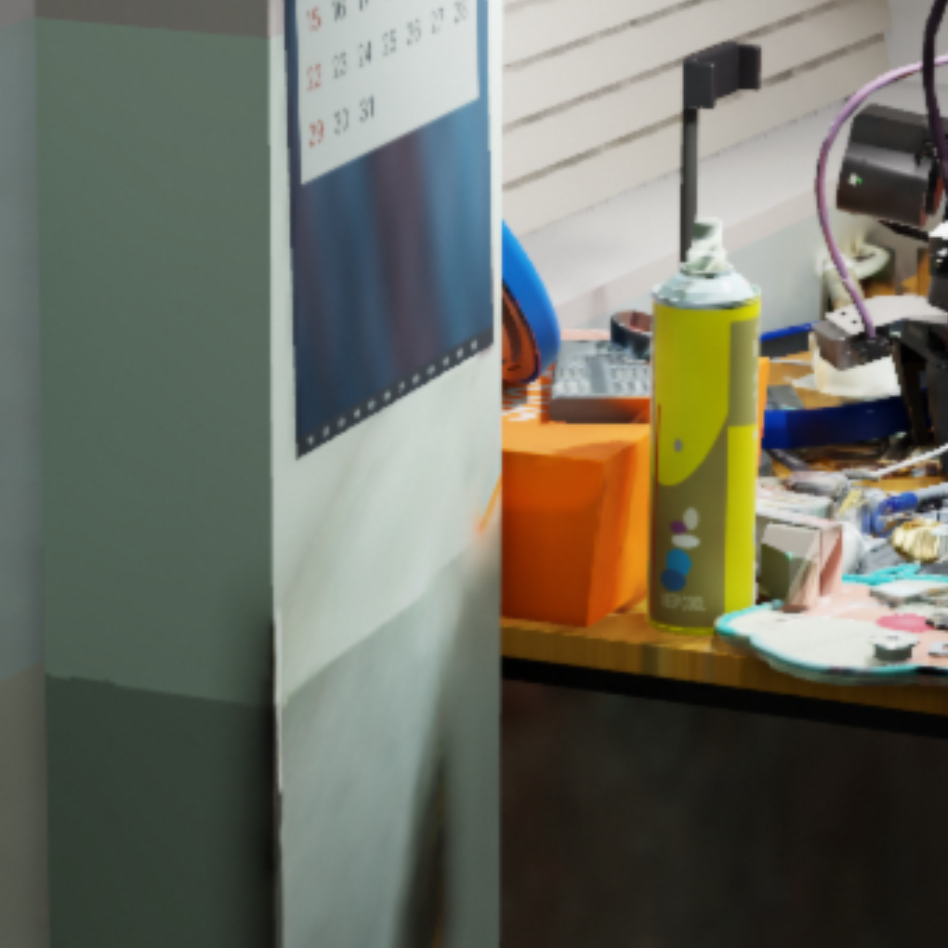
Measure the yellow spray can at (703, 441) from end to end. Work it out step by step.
Real span ≈ 24.9 cm
Endpoints: (701, 635), (706, 217)
Span in pixels = √((706 - 701)² + (635 - 217)²) = 418 px
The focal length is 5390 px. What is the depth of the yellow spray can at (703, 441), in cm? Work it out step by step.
Distance from the camera = focal length × real span / span in pixels = 5390 × 24.9 / 418 = 321.1 cm
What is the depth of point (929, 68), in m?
2.900
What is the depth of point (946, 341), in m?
3.533
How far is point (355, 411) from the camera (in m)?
3.012
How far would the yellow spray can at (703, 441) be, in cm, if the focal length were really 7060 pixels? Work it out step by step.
Distance from the camera = focal length × real span / span in pixels = 7060 × 24.9 / 418 = 420.6 cm
